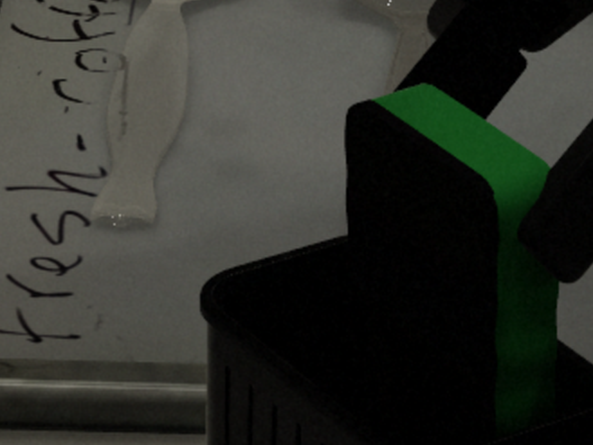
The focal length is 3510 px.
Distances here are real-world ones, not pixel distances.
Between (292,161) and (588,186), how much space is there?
0.35 meters

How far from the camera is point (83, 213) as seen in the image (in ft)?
3.48

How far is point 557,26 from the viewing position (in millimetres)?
802

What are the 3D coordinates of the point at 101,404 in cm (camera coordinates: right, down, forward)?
(-5.4, 5.0, 97.2)

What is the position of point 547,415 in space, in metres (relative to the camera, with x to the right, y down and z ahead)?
(0.055, 0.043, 0.777)

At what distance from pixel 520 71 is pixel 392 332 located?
6.7cm

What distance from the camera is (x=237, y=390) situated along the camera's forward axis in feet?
2.65

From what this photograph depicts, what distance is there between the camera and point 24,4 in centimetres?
119.1

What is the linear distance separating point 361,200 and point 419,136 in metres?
0.03

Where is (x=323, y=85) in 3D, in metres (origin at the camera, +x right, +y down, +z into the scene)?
(0.009, -0.044, 1.136)

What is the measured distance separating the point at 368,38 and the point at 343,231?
132 millimetres

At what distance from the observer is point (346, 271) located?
84.3 cm

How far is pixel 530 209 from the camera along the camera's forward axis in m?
0.75

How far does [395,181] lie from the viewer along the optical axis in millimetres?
771

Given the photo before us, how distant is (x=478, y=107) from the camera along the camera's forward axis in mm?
799

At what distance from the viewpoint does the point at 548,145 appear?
110.0cm
